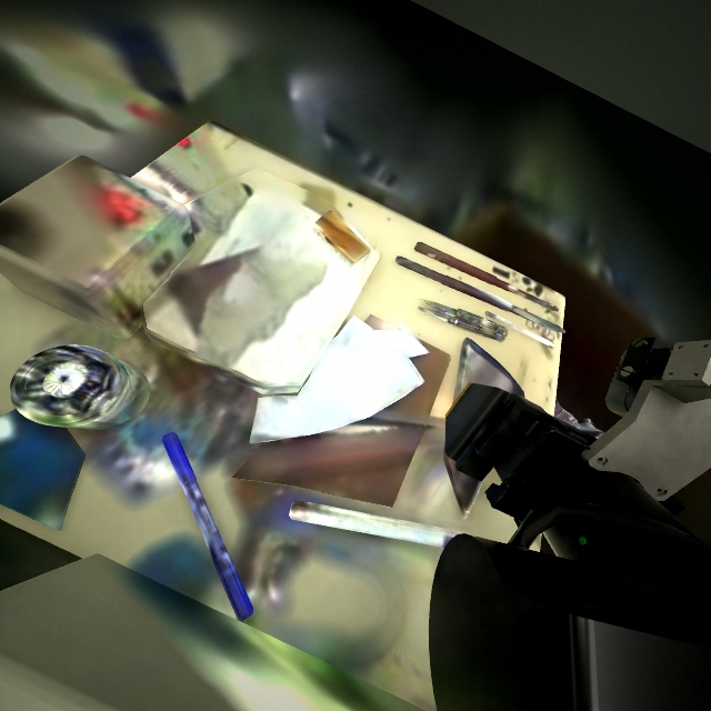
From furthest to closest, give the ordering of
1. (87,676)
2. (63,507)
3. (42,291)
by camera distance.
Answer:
(42,291), (63,507), (87,676)

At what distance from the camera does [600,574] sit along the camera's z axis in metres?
0.098

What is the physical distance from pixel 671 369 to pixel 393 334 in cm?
20.9

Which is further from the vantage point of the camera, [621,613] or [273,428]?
[273,428]

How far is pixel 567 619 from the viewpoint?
65 mm

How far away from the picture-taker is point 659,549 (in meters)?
0.122

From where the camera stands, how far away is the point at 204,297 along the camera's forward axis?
27.5 centimetres

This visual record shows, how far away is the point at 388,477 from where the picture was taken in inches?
10.47

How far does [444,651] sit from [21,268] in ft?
1.100

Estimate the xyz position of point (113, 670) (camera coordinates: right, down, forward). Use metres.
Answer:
(-0.099, 0.129, 0.123)

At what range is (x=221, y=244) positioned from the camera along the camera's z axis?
0.991 feet

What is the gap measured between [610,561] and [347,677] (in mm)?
190

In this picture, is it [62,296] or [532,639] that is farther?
[62,296]

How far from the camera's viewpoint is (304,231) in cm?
33.5

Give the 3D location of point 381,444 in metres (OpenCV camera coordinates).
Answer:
(0.024, 0.083, 0.276)

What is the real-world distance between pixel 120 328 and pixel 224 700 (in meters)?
0.256

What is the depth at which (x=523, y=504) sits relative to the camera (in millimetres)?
179
